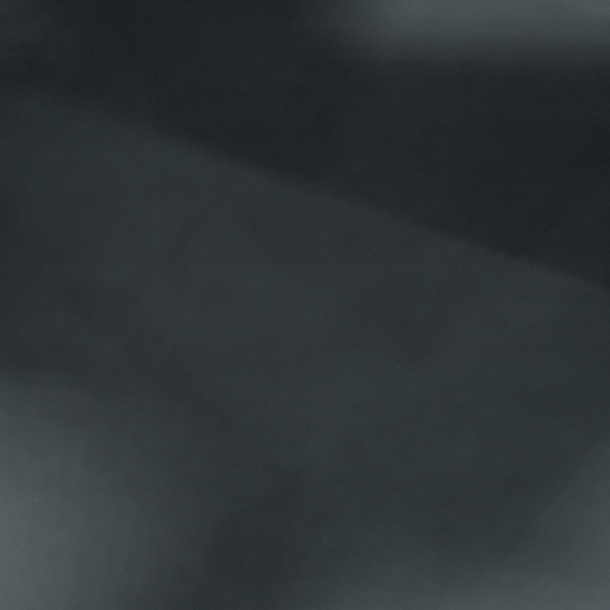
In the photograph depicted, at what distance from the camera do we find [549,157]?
0.236ft

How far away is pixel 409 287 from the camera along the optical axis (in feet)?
0.27

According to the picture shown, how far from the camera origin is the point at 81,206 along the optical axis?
0.08 meters

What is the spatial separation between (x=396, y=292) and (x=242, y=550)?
0.158ft

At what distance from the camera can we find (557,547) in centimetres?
10.2

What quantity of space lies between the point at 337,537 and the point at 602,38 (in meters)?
0.07

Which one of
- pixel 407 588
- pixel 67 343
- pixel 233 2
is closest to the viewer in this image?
pixel 233 2

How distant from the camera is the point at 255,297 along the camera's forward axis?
82 mm

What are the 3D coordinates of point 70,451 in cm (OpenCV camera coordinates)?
(-3.1, 1.9, 9.7)

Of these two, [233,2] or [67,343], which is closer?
[233,2]

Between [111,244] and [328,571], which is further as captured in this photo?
[328,571]

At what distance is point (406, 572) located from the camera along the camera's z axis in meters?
0.11

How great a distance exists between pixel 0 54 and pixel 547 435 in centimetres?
7.5

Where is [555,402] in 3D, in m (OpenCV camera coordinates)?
(0.031, 0.012, 0.088)

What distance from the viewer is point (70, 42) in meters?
0.07

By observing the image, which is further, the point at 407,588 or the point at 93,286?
the point at 407,588

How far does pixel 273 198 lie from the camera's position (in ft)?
0.25

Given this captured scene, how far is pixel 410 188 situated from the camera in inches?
2.93

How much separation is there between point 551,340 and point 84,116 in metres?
0.06

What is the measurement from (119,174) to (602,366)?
0.06m

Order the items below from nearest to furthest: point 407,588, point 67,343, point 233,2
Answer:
point 233,2, point 67,343, point 407,588

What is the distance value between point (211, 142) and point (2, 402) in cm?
4.6

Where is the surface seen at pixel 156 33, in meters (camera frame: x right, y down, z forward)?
(-0.014, -0.025, 0.068)
